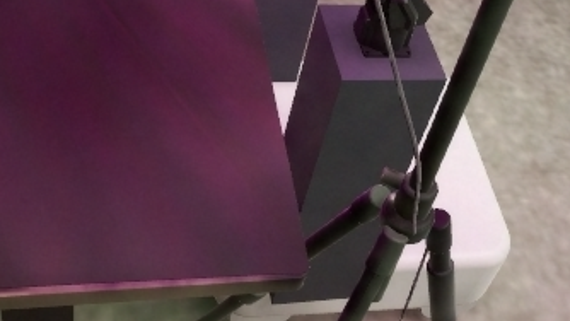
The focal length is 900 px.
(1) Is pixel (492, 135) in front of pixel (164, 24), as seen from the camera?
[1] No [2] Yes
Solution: 1
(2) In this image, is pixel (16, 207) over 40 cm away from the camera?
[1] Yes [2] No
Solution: 1
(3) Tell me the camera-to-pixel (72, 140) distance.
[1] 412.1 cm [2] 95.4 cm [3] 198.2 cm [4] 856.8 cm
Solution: 2
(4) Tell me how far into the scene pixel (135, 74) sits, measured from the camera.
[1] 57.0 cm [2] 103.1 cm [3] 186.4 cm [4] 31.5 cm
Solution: 2
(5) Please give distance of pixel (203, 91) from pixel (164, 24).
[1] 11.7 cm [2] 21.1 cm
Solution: 1
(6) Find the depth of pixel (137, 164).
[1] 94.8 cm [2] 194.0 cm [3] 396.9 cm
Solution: 1
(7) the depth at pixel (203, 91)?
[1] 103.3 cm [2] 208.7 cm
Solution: 1
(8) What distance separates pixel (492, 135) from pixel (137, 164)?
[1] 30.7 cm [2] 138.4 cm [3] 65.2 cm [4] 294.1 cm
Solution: 2
